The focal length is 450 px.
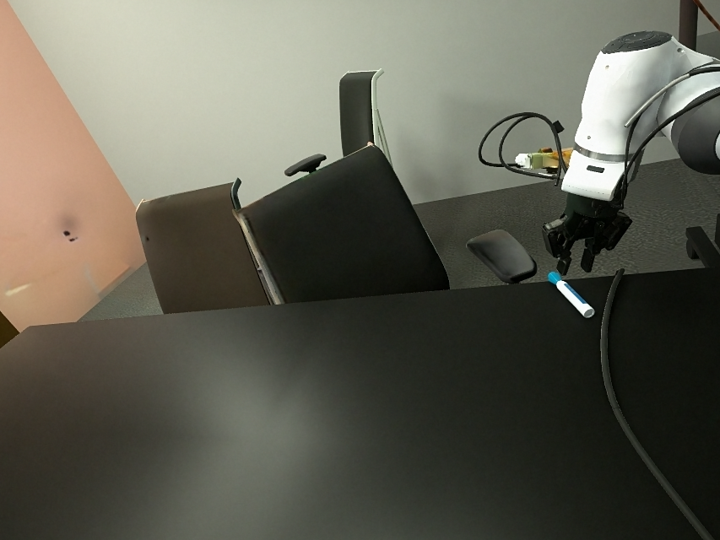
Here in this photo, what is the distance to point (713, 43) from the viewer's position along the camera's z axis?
4.858ft

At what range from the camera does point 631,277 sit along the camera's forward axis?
0.78 m

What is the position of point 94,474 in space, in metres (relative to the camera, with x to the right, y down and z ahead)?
(-0.463, 0.357, 0.786)

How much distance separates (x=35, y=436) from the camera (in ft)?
3.05

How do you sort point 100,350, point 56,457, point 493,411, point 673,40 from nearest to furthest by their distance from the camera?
point 673,40 → point 493,411 → point 56,457 → point 100,350

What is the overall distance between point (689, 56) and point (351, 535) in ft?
2.30

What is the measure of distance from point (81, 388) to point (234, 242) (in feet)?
1.69

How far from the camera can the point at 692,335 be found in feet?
2.12

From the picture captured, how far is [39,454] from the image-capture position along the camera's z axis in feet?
2.88

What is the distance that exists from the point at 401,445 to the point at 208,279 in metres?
0.94

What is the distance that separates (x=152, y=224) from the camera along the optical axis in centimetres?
140.1

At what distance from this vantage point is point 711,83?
1.640 ft

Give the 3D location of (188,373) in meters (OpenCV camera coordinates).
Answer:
(-0.360, 0.217, 0.949)

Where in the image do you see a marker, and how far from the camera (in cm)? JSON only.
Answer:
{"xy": [587, 308], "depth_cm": 72.7}

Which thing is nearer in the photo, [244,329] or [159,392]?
[159,392]

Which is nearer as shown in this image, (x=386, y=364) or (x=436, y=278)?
(x=386, y=364)

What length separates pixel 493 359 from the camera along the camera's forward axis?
723 millimetres

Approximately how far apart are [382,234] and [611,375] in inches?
25.98
